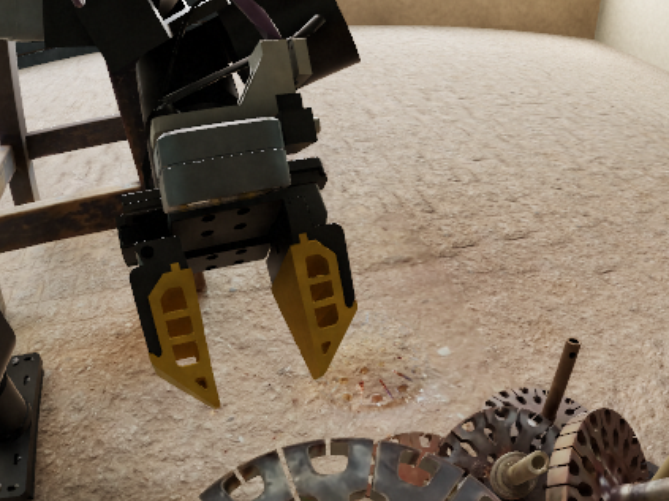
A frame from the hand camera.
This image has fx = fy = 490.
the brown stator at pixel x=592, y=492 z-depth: 267 millimeters
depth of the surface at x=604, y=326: 610 millimeters
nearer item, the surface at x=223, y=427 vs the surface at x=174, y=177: the surface at x=174, y=177
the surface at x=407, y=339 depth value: 589 millimeters
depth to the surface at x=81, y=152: 1042 millimeters
